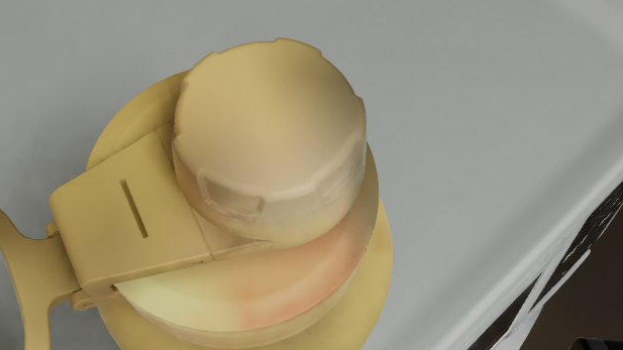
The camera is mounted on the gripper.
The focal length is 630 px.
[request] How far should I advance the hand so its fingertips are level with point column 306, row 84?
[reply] around 5.0 centimetres
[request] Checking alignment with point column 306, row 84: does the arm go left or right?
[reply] right
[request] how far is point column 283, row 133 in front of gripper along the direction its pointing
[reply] around 4.0 centimetres
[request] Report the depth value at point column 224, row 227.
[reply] around 13.4 centimetres
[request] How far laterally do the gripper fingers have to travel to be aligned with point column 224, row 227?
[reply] left 0.6 centimetres
